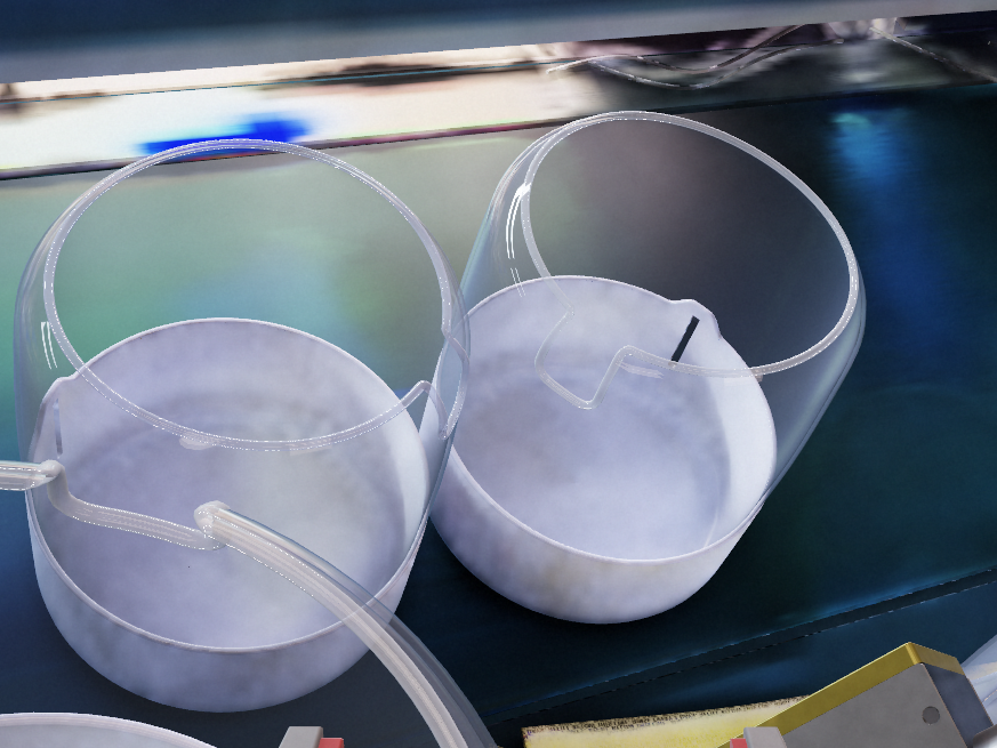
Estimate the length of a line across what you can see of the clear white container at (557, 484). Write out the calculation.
Real size ≈ 24.4 cm
Edges: (512, 600), (742, 140)
Size in pixels = sqrt((742 - 512)^2 + (600 - 140)^2) = 514 px
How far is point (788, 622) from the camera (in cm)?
71.2
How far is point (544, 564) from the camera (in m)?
0.63
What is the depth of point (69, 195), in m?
0.76
